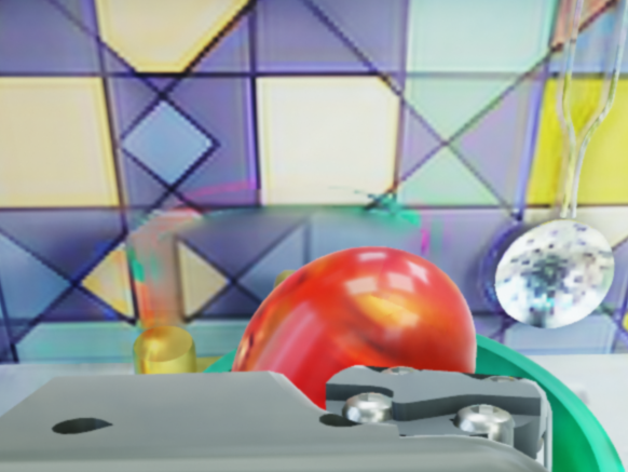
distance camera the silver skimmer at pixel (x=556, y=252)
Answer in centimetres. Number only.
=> 30.0
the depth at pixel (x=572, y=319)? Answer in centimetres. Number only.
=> 31.0
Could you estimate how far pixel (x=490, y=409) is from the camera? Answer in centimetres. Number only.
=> 6.5
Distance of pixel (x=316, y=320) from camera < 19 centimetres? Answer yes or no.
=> yes
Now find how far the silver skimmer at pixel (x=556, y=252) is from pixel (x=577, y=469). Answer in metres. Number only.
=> 0.140
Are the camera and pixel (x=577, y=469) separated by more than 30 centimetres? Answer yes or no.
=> no
